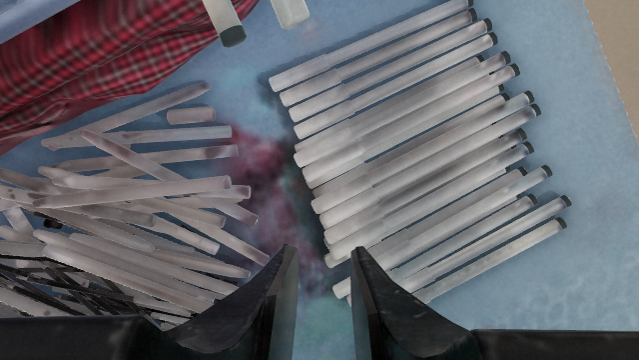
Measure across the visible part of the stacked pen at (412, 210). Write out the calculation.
Physical size: about 14.7 cm
Endpoints: (331, 254), (532, 146)
Size in the image = sqrt((532 - 331)^2 + (254 - 146)^2) = 228 px
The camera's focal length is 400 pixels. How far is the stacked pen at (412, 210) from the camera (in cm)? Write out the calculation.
Distance = focal length * physical size / size in the image = 400 * 14.7 / 228 = 25.8 cm
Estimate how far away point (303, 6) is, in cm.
12.7
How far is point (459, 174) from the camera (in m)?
0.266
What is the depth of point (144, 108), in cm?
28.1
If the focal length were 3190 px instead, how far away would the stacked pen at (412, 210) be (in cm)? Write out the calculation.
Distance = focal length * physical size / size in the image = 3190 * 14.7 / 228 = 205.7 cm
